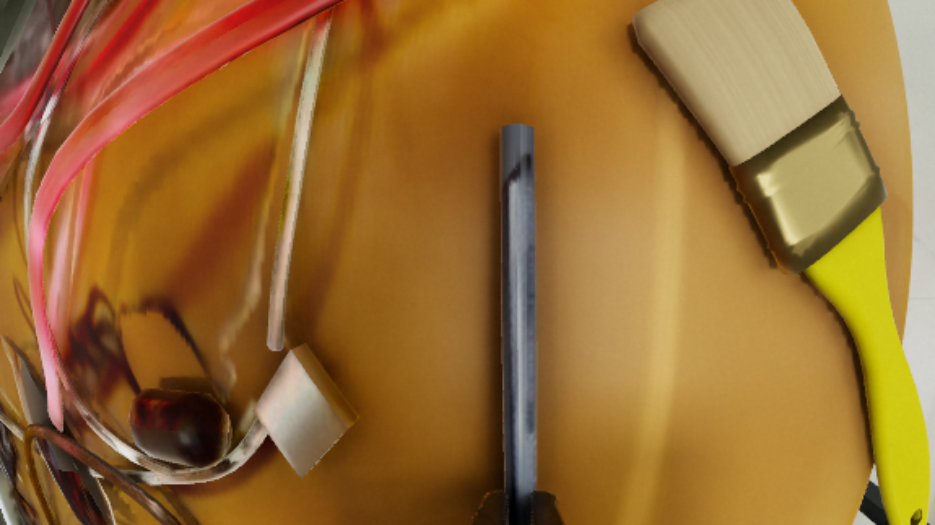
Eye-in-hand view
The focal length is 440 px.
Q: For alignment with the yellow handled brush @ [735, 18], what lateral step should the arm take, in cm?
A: 4 cm to the right
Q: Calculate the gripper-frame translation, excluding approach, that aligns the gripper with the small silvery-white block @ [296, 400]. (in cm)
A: 5 cm to the left / 2 cm up
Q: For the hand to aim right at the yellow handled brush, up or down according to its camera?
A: up
